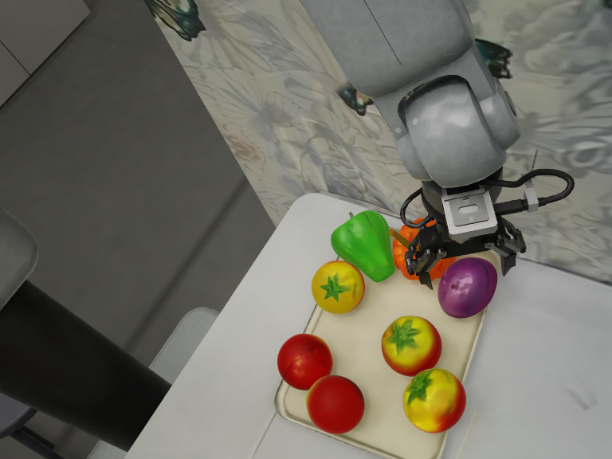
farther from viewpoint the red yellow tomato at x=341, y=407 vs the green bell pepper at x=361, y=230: The green bell pepper
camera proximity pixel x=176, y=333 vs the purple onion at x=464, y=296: The purple onion at x=464, y=296
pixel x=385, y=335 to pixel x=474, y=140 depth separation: 27 centimeters
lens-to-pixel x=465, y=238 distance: 52 centimeters
